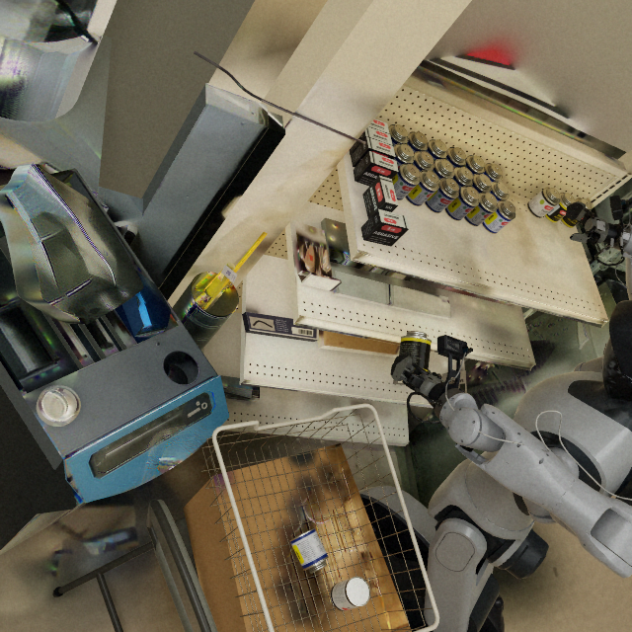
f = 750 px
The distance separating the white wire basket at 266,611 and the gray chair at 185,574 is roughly 20 cm.
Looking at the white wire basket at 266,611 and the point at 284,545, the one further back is the point at 284,545.
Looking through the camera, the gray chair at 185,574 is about 163 cm away.
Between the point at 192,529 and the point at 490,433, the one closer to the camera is the point at 490,433.
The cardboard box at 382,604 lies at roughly 189 cm from the camera.
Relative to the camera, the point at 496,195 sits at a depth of 220 cm.
